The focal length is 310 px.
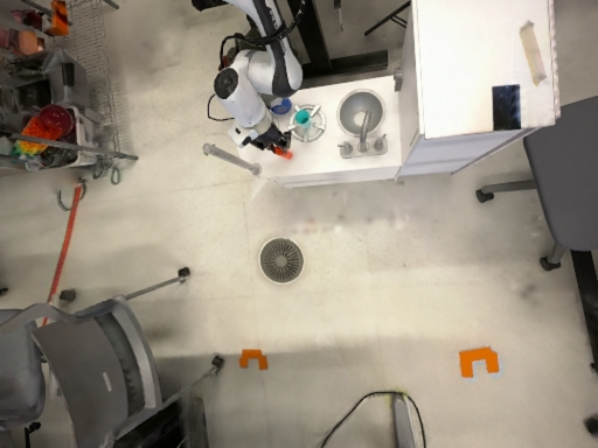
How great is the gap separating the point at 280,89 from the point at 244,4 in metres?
0.180

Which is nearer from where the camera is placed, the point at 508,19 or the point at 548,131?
the point at 508,19

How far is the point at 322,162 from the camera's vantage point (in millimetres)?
1087

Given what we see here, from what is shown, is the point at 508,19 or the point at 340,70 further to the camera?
the point at 340,70

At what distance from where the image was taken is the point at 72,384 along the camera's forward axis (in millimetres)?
969

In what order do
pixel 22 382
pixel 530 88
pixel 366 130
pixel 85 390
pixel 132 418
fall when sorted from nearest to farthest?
pixel 530 88 < pixel 366 130 < pixel 85 390 < pixel 132 418 < pixel 22 382

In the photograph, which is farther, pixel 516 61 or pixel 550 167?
pixel 550 167

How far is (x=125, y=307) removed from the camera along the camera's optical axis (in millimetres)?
1298

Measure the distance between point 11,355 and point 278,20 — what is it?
71.12 inches

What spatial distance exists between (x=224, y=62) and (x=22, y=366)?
1.724 meters

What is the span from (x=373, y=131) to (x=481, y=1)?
17.89 inches

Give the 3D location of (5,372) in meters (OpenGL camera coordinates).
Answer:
(-1.350, -0.685, -1.428)

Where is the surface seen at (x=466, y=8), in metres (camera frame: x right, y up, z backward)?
(0.343, 0.441, -0.636)

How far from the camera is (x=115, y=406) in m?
1.102

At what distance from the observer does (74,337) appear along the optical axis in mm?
1075

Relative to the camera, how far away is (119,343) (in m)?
1.319

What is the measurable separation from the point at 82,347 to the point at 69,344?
0.046 m

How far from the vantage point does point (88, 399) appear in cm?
100.3

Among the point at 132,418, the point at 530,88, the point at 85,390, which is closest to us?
the point at 530,88

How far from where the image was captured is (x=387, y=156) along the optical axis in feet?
3.408

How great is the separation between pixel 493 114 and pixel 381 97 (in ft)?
1.564

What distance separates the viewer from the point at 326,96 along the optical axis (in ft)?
3.552

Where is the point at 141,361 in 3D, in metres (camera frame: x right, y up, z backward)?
(-0.634, -0.554, -1.254)
